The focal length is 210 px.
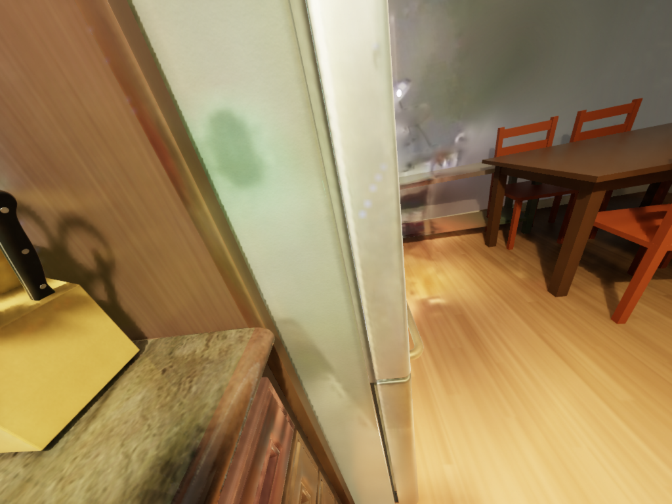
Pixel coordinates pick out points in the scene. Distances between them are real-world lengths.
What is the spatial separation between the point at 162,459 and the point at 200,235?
0.626 ft

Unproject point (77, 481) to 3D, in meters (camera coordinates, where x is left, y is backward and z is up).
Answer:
(0.204, -0.168, -0.181)

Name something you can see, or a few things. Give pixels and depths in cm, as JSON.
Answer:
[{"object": "steak knife", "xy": [29, 265], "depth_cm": 19.1}]

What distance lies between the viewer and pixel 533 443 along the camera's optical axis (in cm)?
78.3

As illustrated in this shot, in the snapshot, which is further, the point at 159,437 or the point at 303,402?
the point at 303,402

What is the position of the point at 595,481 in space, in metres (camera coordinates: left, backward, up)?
(-0.831, -0.682, -0.735)

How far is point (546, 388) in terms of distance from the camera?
0.924 meters

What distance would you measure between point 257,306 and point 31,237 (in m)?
0.252

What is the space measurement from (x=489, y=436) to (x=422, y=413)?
243mm

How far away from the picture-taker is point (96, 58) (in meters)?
0.159

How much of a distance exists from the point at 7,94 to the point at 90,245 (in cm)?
13.6

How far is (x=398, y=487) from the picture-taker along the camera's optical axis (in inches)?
23.96

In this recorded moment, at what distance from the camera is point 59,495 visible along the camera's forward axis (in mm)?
163

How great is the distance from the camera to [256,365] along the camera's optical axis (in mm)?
243

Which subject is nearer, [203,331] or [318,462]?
[203,331]

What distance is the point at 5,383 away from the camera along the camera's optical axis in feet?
0.576

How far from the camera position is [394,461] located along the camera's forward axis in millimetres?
528
